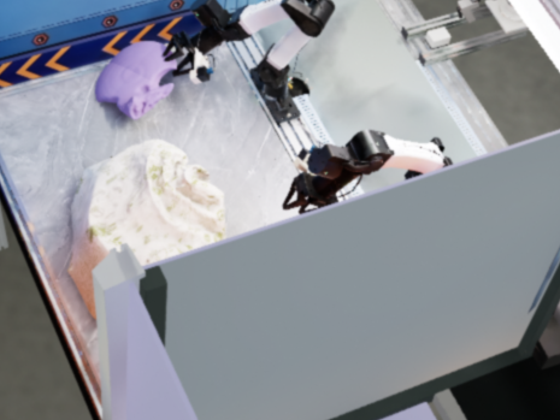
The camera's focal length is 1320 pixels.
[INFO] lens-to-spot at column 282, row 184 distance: 11 feet
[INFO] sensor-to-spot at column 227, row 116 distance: 12 feet
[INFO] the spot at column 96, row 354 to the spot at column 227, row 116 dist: 3 feet
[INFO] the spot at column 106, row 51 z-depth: 12 feet
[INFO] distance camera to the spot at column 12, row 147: 11 feet
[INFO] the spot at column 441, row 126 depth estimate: 12 feet
